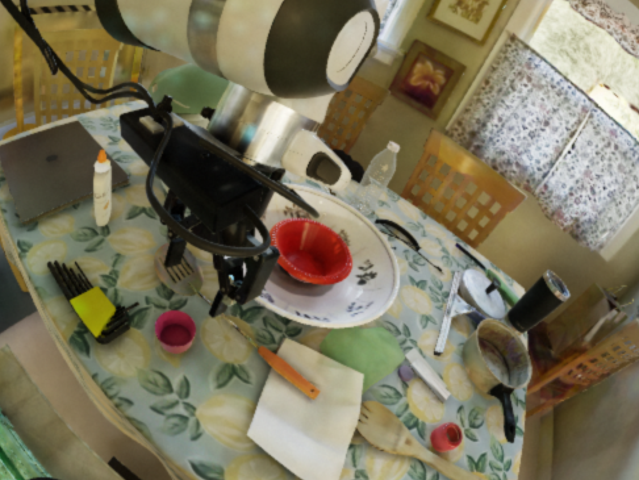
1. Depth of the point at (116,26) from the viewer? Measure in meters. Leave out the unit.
0.134
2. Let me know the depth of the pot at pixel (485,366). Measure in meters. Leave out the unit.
0.471
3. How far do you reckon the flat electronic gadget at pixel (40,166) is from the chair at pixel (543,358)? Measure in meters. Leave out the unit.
1.962
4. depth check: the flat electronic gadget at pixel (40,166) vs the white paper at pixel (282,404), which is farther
flat electronic gadget
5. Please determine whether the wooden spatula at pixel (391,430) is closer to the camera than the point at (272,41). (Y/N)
N.
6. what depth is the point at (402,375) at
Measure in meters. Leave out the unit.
0.455
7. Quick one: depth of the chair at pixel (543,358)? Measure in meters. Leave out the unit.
1.165
